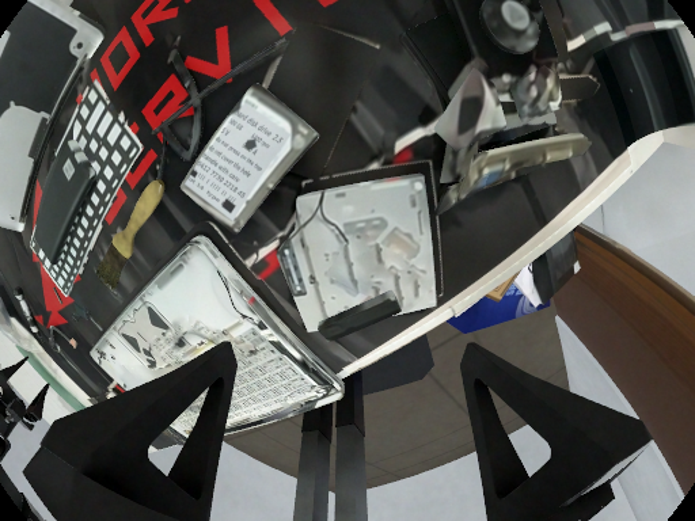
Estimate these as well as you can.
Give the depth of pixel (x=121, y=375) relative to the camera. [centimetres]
The z-distance from the camera to pixel (x=121, y=375) is 32.0 centimetres.
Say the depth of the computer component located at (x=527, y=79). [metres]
The distance from the camera to the computer component located at (x=527, y=79) is 0.143 metres.
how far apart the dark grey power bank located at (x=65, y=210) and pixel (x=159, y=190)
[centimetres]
The direct distance between the dark grey power bank located at (x=65, y=210) and pixel (x=159, y=190) works out to 15.3 centimetres.
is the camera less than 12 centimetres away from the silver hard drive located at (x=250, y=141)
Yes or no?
no
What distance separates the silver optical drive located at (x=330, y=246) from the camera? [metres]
The silver optical drive located at (x=330, y=246) has a depth from the camera of 0.234 metres.
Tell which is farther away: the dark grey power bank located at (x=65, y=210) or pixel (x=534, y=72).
As for the dark grey power bank located at (x=65, y=210) and pixel (x=534, y=72), the farther away is the dark grey power bank located at (x=65, y=210).
